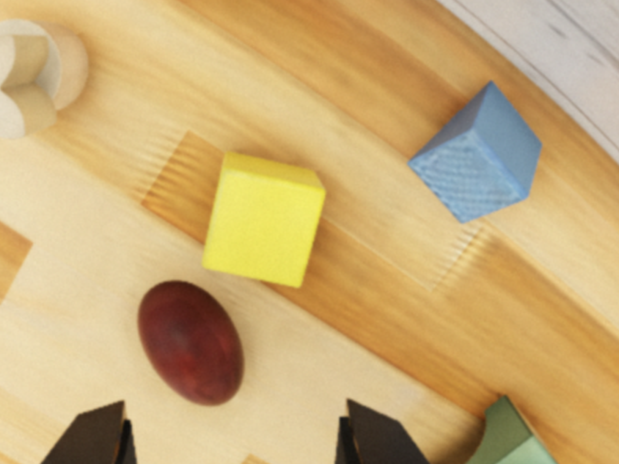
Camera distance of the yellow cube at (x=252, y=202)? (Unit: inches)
6.6 inches
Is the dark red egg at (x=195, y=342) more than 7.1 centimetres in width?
Nope
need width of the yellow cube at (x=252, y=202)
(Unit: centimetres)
2.9 centimetres
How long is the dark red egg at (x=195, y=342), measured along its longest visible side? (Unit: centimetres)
4.8 centimetres
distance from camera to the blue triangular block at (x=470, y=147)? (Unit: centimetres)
17.4 centimetres
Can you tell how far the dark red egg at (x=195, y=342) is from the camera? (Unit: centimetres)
19.7 centimetres
